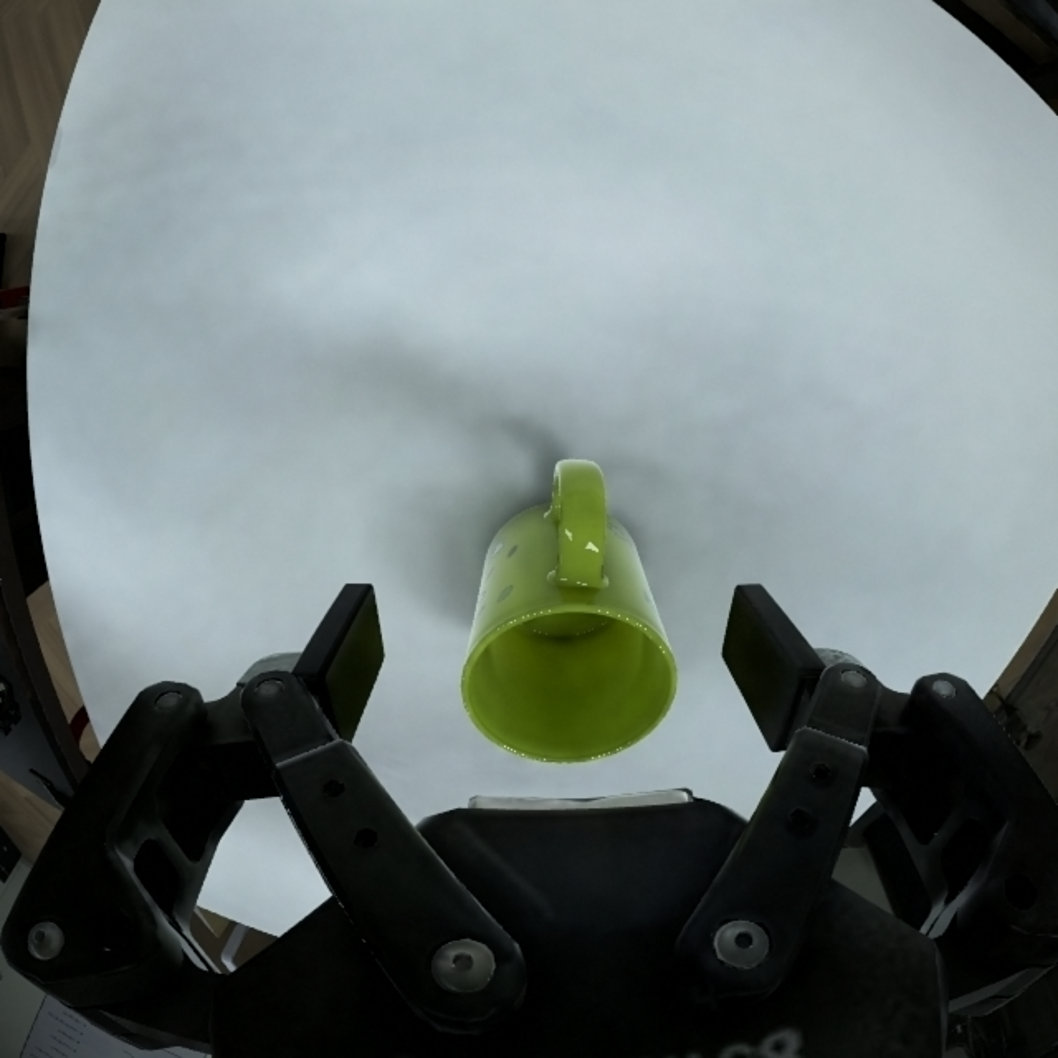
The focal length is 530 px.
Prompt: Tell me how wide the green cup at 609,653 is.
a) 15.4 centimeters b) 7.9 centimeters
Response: b)

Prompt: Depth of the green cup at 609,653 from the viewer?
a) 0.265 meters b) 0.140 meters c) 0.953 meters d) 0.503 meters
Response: a)

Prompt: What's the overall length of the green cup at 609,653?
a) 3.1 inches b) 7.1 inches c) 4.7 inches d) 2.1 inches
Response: c)

